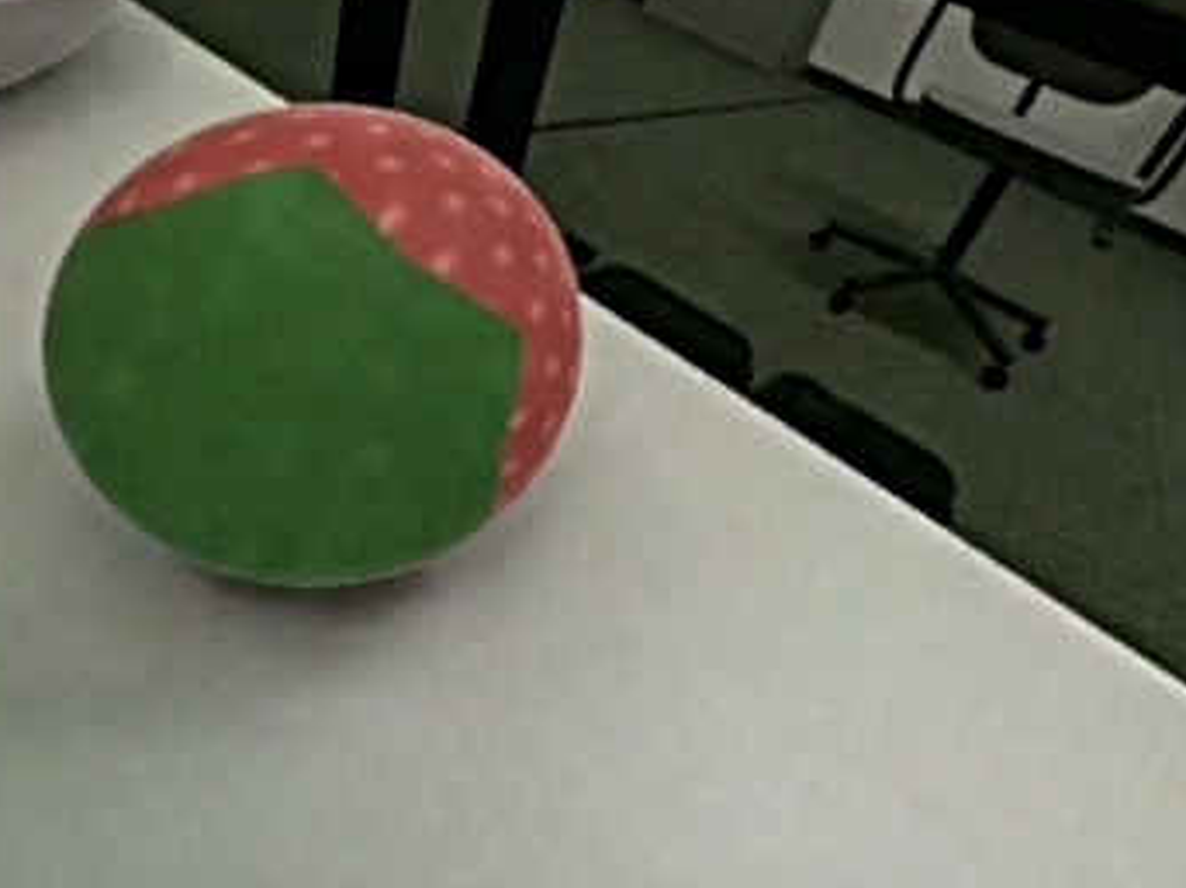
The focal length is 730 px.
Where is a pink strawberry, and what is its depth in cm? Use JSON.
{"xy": [402, 395], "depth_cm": 5.5}
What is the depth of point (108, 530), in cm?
7.5
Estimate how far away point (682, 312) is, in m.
1.08
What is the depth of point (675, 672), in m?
0.08
